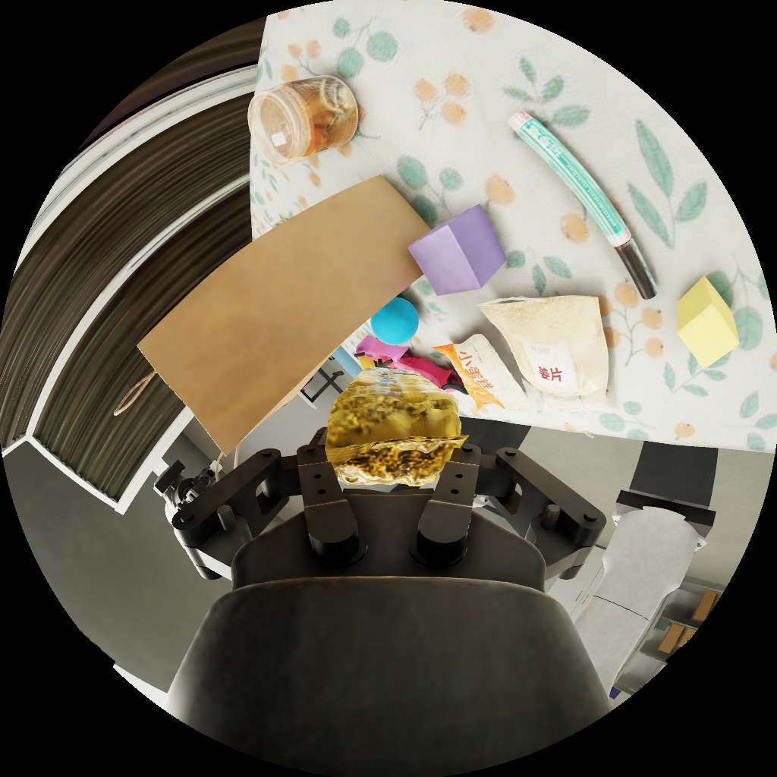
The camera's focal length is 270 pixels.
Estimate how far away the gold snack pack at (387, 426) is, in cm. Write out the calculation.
Physical size ≈ 5.9 cm
Edge pixels: (327, 424), (460, 430)
Size in pixels = √((460 − 327)² + (430 − 424)²) = 133 px
Distance = focal length × physical size / size in pixels = 270 × 5.9 / 133 = 12.0 cm
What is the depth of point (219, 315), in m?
0.165
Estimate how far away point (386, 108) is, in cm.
13.3
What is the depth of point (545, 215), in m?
0.140
